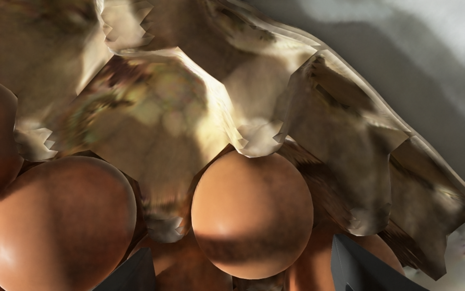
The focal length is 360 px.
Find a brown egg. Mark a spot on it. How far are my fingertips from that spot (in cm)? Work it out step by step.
Where the fingertips would meet: pixel (241, 256), depth: about 11.4 cm
Brown egg: pixel (262, 205), depth: about 10.2 cm
Ahead = object depth - fingertip depth = 10.2 - 11.4 = -1.2 cm
Right of the fingertips: about 0.6 cm
Down from the fingertips: about -1.8 cm
Distance = sqrt(ahead^2 + right^2 + down^2) = sqrt((-1.2)^2 + 0.6^2 + (-1.8)^2) = 2.2 cm
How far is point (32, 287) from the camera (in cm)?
10.2
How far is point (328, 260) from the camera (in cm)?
12.3
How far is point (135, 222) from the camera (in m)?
0.13
